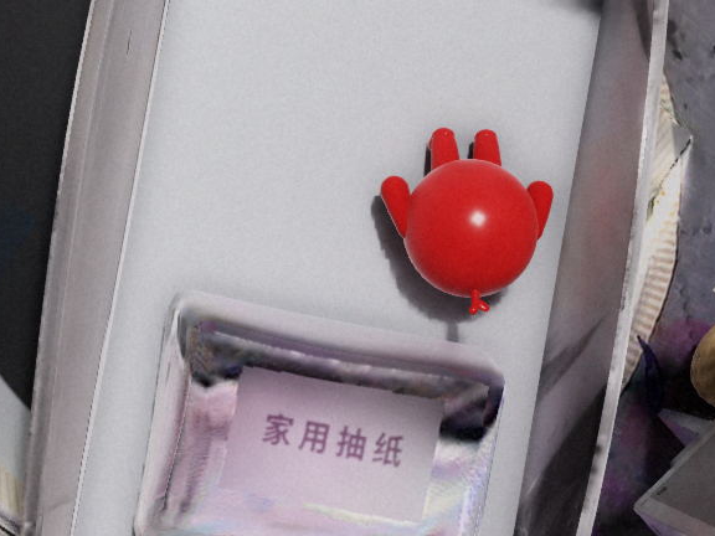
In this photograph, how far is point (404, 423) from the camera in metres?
0.563

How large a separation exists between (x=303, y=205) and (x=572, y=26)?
0.128 metres

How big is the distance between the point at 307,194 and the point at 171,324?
76 mm

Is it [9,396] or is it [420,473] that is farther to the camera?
[9,396]

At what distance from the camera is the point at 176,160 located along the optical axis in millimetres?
614

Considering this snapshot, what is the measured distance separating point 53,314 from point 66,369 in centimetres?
2.4

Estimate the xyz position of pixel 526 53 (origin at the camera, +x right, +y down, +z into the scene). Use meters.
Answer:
(0.067, -0.084, 0.631)

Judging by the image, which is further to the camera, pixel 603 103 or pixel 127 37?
pixel 603 103

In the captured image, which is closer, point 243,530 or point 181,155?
point 243,530

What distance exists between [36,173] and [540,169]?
195 mm

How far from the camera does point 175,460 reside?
0.559 meters

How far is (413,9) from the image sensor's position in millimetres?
625

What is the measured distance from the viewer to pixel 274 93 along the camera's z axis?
24.34 inches

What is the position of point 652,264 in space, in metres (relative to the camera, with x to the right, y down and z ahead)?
(0.118, -0.001, 0.641)

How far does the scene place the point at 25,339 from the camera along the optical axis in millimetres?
610

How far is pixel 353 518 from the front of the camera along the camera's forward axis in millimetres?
565

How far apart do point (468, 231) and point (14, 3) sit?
194mm

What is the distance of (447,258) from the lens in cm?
58.2

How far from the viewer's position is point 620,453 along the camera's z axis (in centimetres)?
64.0

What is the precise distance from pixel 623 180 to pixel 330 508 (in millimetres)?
157

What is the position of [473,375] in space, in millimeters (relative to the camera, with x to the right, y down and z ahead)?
(41, 38, 569)
